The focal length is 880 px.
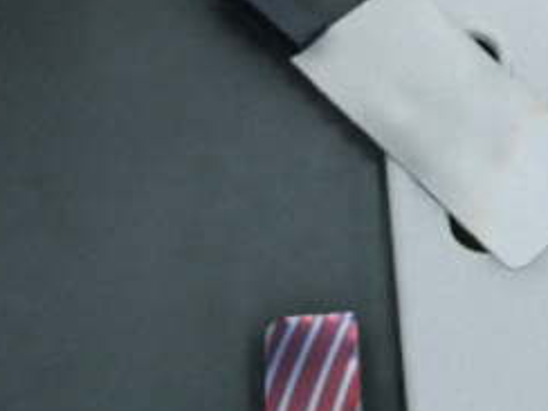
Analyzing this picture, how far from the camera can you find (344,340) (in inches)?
9.21

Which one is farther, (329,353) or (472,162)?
(472,162)

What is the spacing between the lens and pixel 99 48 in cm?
31.2

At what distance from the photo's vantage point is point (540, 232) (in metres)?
0.245

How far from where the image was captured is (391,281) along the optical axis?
0.254 metres

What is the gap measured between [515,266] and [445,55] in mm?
76

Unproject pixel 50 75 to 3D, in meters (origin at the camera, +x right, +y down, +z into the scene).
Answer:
(-0.074, -0.043, 0.309)

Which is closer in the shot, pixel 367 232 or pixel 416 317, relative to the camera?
pixel 416 317

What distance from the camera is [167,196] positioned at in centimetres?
28.0

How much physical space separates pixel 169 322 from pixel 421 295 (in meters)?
0.073

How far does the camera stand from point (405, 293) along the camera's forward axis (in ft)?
0.804

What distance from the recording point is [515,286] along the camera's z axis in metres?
0.241

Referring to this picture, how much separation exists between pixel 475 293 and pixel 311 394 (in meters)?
0.055

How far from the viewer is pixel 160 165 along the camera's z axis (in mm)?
286

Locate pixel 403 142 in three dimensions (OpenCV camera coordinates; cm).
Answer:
(3.9, -1.9, 26.7)

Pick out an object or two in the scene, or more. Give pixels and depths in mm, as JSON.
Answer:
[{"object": "toy cleaver", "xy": [405, 61], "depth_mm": 281}, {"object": "red striped flat block", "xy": [313, 405], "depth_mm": 226}]

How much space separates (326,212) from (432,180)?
3.4 centimetres
